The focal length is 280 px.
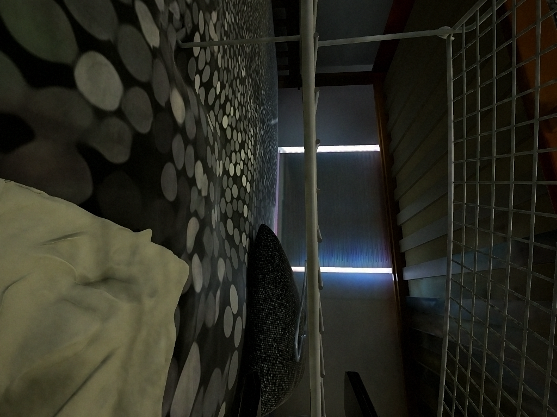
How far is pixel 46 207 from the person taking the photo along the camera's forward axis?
14.2 cm

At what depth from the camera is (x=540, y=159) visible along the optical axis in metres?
0.56

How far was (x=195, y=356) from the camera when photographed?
1.167 feet

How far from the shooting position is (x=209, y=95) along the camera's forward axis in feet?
1.71

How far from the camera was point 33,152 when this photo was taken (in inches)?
5.91

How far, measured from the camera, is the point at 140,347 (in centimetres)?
20.1

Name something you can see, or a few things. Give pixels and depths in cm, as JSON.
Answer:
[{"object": "white hanger", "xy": [297, 359], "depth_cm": 61.6}, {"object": "white wire shelf rack", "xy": [310, 37], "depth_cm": 14.0}]

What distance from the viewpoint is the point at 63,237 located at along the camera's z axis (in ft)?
0.49

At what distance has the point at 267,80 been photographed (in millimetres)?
1107

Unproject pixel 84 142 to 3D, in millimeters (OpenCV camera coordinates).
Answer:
(-125, -43, 179)

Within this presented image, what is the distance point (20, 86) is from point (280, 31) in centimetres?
181.0

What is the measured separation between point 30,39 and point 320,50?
1.91 m

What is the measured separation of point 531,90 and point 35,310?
387 mm

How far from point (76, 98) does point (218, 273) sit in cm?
36.9

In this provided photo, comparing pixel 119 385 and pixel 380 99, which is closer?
pixel 119 385

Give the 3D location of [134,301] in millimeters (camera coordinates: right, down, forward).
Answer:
(-89, 57, 171)

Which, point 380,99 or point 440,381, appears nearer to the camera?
point 440,381

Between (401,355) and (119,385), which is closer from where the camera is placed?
(119,385)
